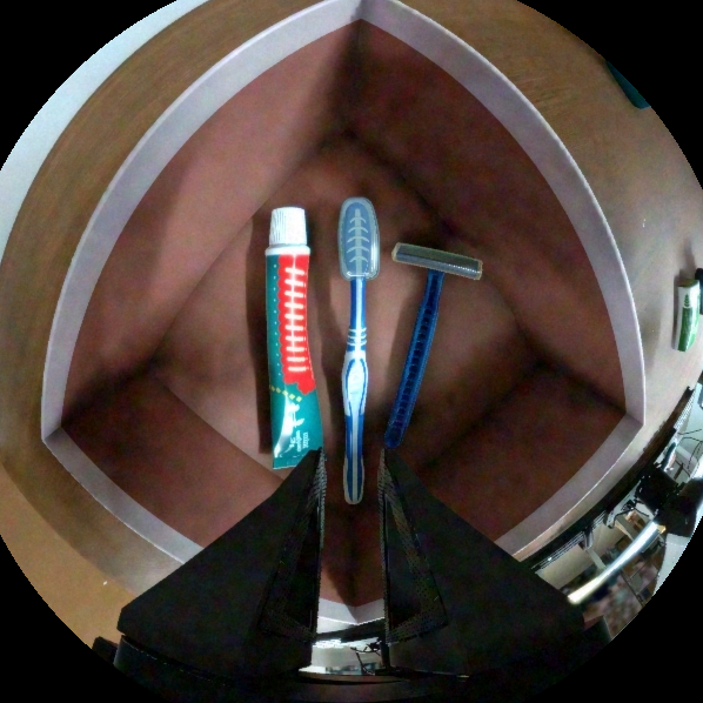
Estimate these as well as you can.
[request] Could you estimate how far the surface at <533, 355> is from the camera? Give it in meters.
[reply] I'd say 0.154 m.
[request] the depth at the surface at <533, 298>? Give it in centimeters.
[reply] Maybe 10.9 cm.
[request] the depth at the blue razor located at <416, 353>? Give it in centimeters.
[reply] Roughly 14.1 cm from the viewpoint.
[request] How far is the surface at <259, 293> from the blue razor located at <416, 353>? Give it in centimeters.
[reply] I'd say 8.9 cm.
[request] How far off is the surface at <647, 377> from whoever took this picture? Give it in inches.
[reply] Close to 7.1 in.
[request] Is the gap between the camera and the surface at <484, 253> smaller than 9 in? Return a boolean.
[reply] True
